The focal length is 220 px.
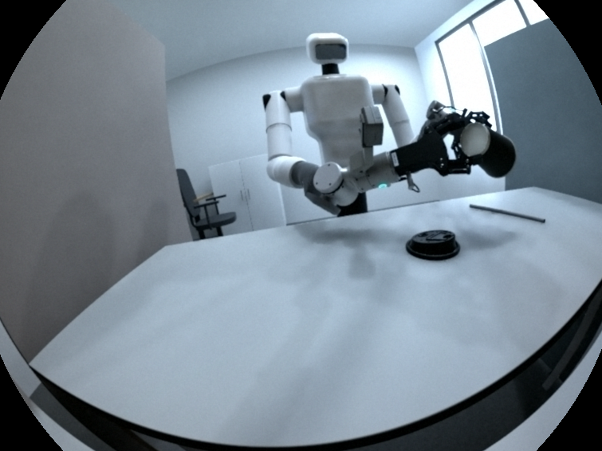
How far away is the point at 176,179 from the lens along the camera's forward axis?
0.685 meters

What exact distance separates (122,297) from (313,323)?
1.094 ft

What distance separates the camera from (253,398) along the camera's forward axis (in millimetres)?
125

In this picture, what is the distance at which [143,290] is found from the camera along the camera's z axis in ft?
1.018

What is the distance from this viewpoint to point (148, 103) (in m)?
0.508

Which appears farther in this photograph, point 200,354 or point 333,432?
point 200,354

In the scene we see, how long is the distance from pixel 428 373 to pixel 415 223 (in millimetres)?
357

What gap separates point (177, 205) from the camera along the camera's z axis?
2.216 ft

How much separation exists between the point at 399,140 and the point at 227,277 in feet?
2.534

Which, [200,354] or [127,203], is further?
[127,203]

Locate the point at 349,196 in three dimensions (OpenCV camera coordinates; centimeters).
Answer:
(9.2, -5.5, 41.5)

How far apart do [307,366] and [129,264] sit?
0.471 m

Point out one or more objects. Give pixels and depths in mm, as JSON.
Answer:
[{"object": "black cup lid", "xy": [440, 245], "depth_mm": 267}]

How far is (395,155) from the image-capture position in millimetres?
346

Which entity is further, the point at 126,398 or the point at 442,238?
the point at 442,238

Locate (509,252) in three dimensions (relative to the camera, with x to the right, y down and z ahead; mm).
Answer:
(307, 39, 229)

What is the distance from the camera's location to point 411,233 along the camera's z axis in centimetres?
38.0

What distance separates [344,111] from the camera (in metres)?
0.697
